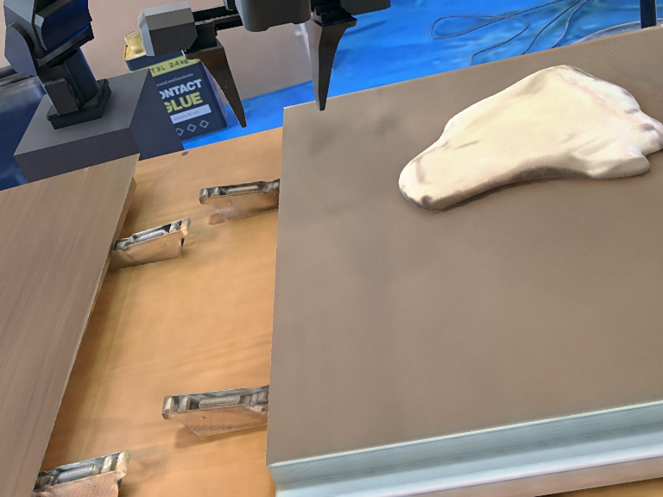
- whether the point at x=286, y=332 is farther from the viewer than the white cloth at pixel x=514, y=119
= nope
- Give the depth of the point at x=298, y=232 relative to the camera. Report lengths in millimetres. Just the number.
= 703
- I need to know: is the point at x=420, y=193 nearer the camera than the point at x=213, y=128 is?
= yep
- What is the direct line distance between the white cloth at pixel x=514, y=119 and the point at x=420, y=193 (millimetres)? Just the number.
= 109
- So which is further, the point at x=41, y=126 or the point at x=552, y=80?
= point at x=41, y=126
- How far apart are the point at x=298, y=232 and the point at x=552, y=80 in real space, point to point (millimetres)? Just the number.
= 252
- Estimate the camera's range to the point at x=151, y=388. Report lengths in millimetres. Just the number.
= 656
